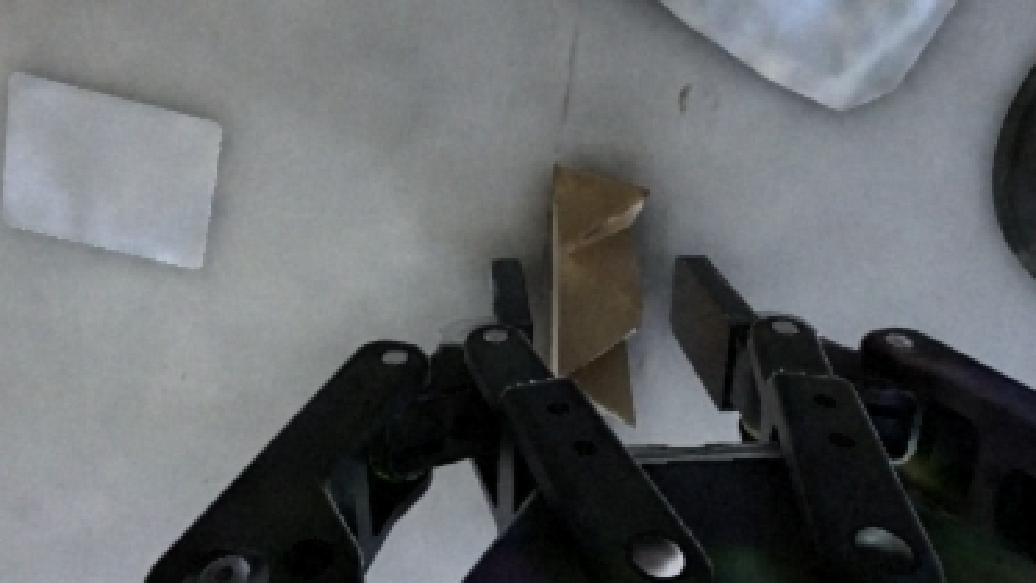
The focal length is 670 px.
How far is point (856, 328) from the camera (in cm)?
18.8
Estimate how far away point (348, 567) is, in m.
0.08
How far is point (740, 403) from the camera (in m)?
0.14
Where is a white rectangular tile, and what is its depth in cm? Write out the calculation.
Position in the image: (156, 192)
Endpoints: (5, 147), (213, 195)
Size in pixels = sqrt((213 - 5)**2 + (195 - 147)**2) = 213 px
True size ~ 5.1 cm
Distance = focal length * true size / size in pixels = 670 * 5.1 / 213 = 16.0 cm
